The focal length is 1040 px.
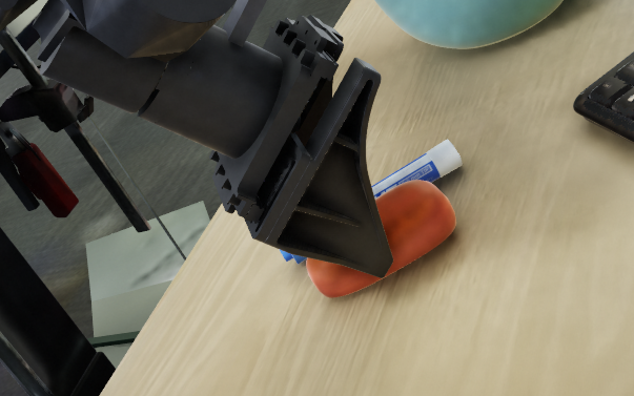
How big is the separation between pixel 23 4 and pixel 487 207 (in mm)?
267

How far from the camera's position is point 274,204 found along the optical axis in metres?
0.503

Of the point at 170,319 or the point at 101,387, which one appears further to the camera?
the point at 101,387

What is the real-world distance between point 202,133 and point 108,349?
6.141 ft

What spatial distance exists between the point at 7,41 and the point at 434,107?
38.8 cm

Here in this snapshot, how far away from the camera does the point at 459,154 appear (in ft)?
2.099

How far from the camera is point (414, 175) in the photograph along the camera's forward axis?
0.616m

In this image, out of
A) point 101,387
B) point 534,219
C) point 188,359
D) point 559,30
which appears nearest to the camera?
point 534,219

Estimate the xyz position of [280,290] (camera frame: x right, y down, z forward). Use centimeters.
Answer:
(-2.2, 5.4, 61.1)

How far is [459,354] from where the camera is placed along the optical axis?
488mm

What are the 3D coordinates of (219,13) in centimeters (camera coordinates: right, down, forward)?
(-4.0, -7.6, 42.6)

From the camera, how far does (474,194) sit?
1.952ft

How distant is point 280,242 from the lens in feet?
1.690

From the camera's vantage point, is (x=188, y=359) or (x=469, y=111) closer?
(x=188, y=359)

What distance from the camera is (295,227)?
0.530 m

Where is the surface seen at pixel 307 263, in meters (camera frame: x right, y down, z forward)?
(-0.005, 0.036, 0.575)

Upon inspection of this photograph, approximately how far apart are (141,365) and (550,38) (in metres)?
0.348

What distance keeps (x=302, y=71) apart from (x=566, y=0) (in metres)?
0.326

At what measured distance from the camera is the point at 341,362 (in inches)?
20.73

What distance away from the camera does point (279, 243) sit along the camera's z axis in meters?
0.513

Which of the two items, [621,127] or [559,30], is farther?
[559,30]

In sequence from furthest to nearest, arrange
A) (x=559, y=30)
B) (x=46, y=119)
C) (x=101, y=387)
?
(x=101, y=387) > (x=46, y=119) > (x=559, y=30)

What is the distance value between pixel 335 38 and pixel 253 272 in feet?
0.591
